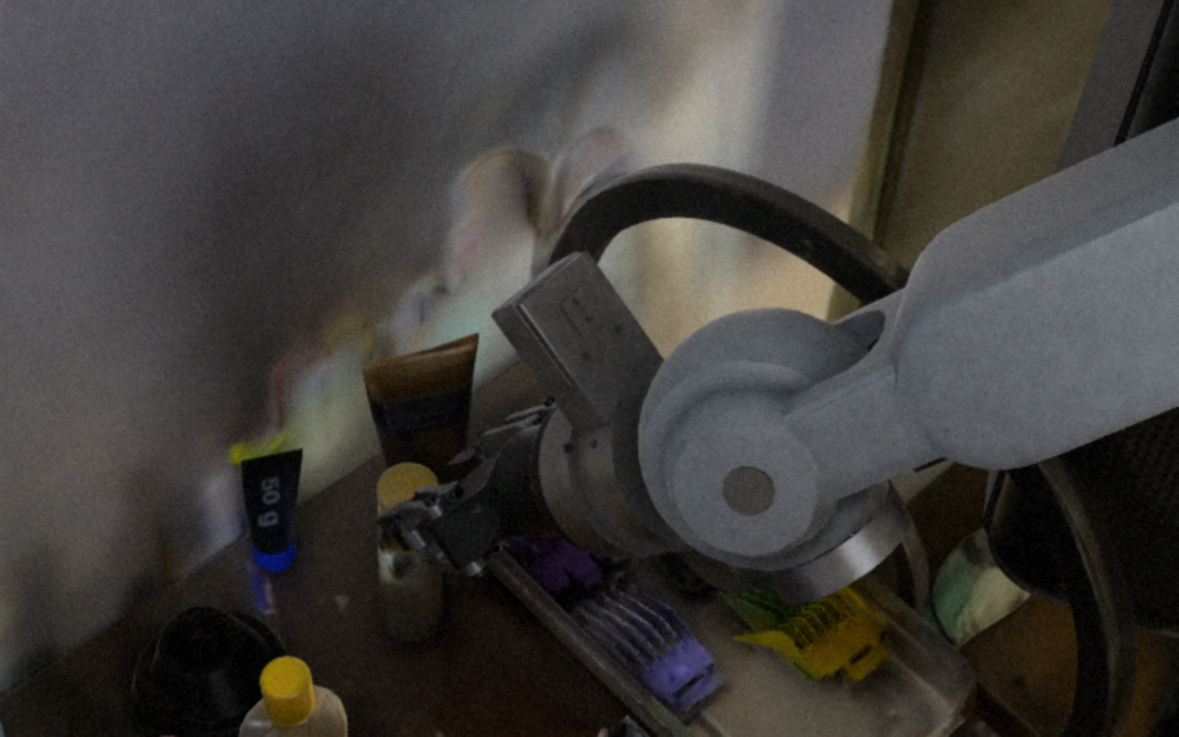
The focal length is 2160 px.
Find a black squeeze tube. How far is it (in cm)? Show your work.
Location: (272, 525)
Edges: (244, 501), (296, 501)
Span in the image = 296 - 244 = 52 px
Actual span ~ 2.7 cm
Distance from the camera = focal length * actual span / span in the image = 2160 * 2.7 / 52 = 112.2 cm
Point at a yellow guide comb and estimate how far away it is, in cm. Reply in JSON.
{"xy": [838, 639], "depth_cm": 110.6}
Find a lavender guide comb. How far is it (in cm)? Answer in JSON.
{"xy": [665, 680], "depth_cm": 109.1}
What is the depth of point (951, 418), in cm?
73.6
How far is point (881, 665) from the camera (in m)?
1.13
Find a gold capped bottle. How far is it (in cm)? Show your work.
Location: (398, 585)
Edges: (379, 586), (441, 586)
Span in the image = 441 - 379 = 62 px
Actual span ~ 3.2 cm
Distance from the camera = focal length * actual span / span in the image = 2160 * 3.2 / 62 = 111.5 cm
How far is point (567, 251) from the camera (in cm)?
117.4
